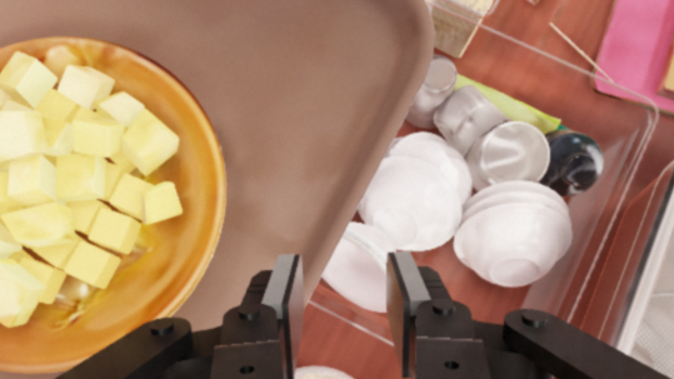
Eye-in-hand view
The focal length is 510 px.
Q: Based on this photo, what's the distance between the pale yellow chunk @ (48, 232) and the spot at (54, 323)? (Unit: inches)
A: Around 2.1 in, point to point.
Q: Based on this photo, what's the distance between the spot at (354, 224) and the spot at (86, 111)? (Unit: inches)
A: Around 8.2 in, point to point.
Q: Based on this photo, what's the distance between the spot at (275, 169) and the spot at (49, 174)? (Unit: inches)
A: Around 4.9 in, point to point.
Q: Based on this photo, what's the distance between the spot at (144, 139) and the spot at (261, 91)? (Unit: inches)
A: Around 3.3 in, point to point.
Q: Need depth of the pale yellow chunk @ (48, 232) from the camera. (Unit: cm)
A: Around 27.0 cm.
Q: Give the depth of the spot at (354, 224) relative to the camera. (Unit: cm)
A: Its depth is about 42.2 cm.
